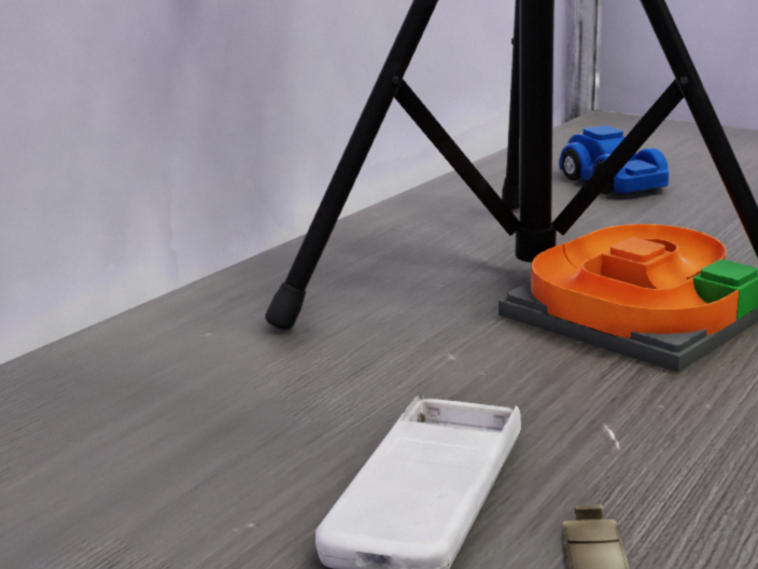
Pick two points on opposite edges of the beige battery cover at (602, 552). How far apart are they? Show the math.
Actual size ≈ 2.4 cm
Opposite edges: (567, 558), (624, 549)
Apparent size = √((624 - 567)² + (558 - 549)²) = 58 px
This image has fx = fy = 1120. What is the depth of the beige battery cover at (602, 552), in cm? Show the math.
Depth = focal length · actual size / apparent size = 1120 · 2.4 / 58 = 46.3 cm
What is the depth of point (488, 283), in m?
0.736
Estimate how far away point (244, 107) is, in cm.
79.8
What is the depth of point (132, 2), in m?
0.690
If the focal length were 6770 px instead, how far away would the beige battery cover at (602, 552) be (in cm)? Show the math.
Depth = focal length · actual size / apparent size = 6770 · 2.4 / 58 = 280.1 cm
